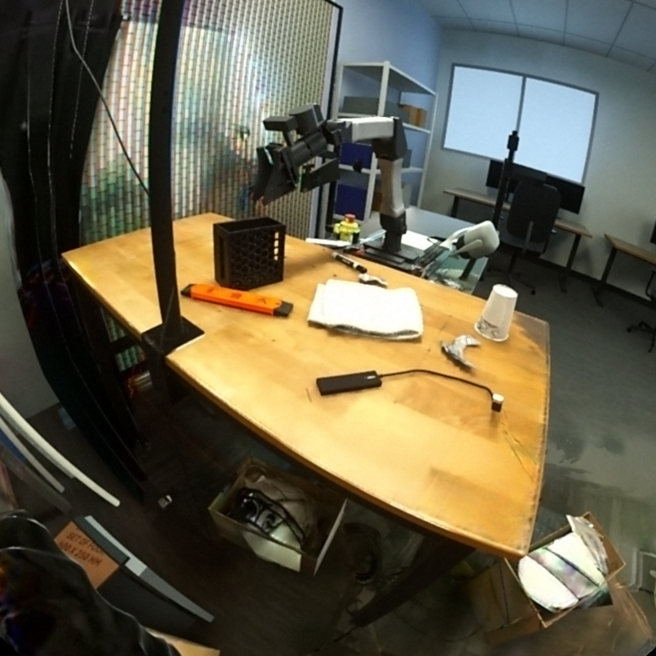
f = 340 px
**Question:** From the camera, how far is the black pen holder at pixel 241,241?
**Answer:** 63.8 cm

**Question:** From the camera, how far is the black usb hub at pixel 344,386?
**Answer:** 45.3 cm

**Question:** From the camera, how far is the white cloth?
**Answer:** 61.1 cm

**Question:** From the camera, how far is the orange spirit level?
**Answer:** 61.9 cm

